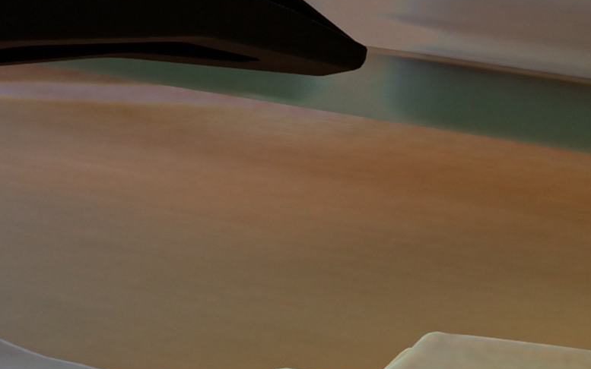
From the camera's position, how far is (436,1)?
4.618ft

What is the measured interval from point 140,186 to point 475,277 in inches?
6.89

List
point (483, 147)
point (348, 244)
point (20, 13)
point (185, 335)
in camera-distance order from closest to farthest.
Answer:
1. point (20, 13)
2. point (185, 335)
3. point (348, 244)
4. point (483, 147)

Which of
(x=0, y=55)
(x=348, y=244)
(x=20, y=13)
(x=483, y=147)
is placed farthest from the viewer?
(x=483, y=147)

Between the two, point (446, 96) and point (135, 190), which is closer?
point (135, 190)

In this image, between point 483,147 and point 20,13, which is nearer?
point 20,13

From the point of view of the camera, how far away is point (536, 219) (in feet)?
3.980

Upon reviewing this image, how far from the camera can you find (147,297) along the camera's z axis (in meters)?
1.097

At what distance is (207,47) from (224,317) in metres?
0.525

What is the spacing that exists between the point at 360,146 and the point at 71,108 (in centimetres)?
13.2

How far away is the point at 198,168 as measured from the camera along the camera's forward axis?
1.294m

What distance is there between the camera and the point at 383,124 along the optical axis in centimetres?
138.0

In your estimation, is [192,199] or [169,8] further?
[192,199]

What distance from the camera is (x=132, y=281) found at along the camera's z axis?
1118mm

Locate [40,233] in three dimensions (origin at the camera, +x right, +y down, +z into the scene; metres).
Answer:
(-0.082, 0.016, 1.185)

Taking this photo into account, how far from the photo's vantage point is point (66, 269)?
1.134 metres

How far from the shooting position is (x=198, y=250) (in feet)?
3.812

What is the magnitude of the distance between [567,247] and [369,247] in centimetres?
6.3

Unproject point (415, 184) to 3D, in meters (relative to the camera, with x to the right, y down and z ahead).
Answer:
(0.042, 0.000, 1.269)

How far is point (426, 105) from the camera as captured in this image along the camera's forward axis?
1.405m

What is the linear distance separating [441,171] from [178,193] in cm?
10.1

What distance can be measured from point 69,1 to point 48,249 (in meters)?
0.660

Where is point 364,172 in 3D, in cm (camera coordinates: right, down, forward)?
(2.4, -0.4, 128.8)
